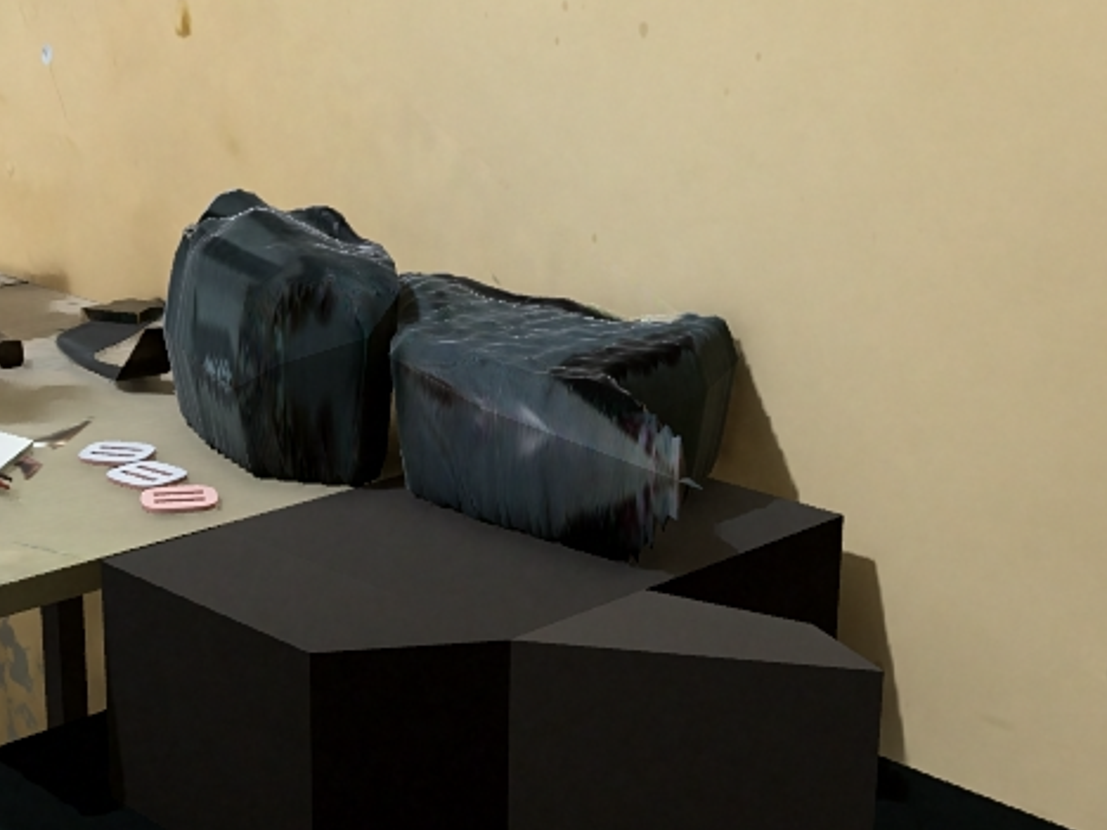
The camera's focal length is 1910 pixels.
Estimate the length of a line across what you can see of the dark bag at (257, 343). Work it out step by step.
Actual size ≈ 18.1 cm
Edge pixels: (199, 437), (340, 212)
Size in the image = √((340 - 199)² + (437 - 212)²) = 266 px
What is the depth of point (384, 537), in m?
1.043
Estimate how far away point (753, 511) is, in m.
1.082
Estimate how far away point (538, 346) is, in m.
1.066
